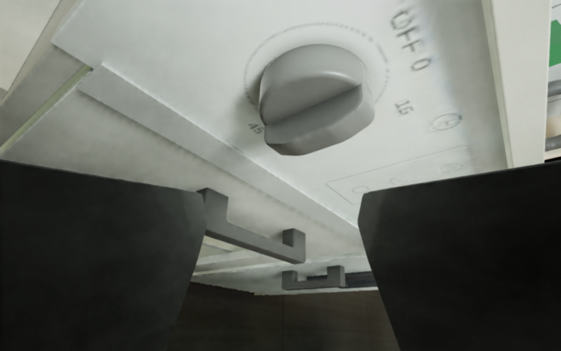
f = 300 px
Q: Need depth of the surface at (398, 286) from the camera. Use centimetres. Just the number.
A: 6.2
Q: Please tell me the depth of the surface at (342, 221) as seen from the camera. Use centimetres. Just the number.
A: 23.9
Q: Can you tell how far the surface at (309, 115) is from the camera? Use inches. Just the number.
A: 4.0
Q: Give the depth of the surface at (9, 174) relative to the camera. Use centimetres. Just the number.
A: 2.7
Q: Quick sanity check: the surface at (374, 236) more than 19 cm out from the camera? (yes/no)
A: No.
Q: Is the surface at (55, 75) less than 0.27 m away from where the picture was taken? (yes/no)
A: Yes.
